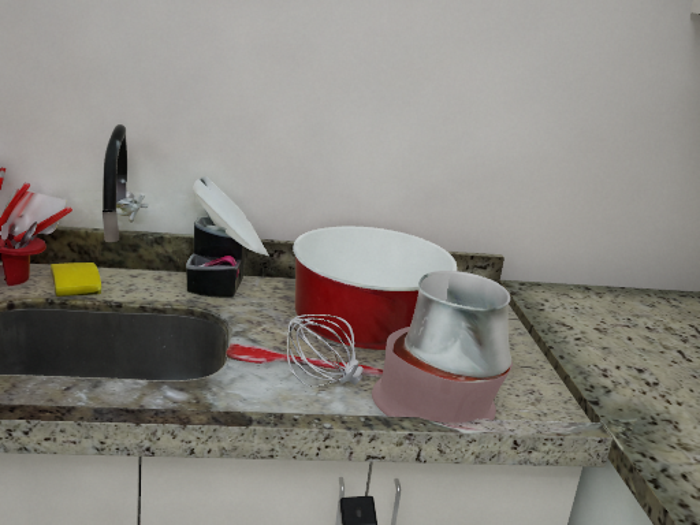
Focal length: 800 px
the red spatula at column 252, row 356 distance to camera (metres): 1.34
range to the wire whisk at column 357, row 376 (metres): 1.30
range the pink plastic tub at column 398, row 391 to the red spatula at column 252, row 356 (metres): 0.27
which farther the black sponge caddy at column 211, row 276 vs the silver metal container at column 454, row 308: black sponge caddy
farther of the white utensil at column 215, row 207 and the pink plastic tub at column 398, row 391: white utensil
distance from camera to pixel column 680, row 311 (metres): 1.72
the yellow sponge at column 78, row 280 z distance from camera (metres): 1.50
